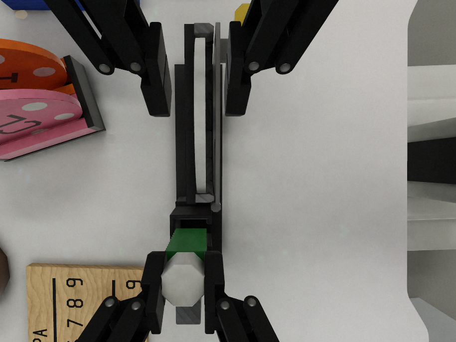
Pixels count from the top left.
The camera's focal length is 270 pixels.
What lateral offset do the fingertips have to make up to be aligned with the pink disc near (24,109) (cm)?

left 11.2 centimetres

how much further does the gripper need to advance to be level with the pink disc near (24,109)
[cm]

9.2 centimetres

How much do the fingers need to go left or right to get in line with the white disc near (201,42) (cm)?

right 0.7 centimetres

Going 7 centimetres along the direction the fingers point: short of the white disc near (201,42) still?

yes

